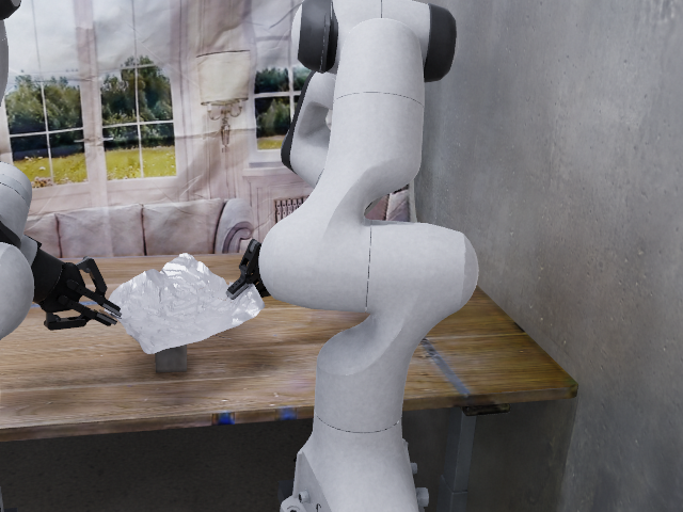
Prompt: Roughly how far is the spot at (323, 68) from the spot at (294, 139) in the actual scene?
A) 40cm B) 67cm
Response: A

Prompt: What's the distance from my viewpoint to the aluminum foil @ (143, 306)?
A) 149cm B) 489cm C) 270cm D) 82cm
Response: A

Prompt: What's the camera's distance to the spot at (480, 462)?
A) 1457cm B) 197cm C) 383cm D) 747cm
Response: B

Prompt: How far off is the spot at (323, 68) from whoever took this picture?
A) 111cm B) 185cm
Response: A

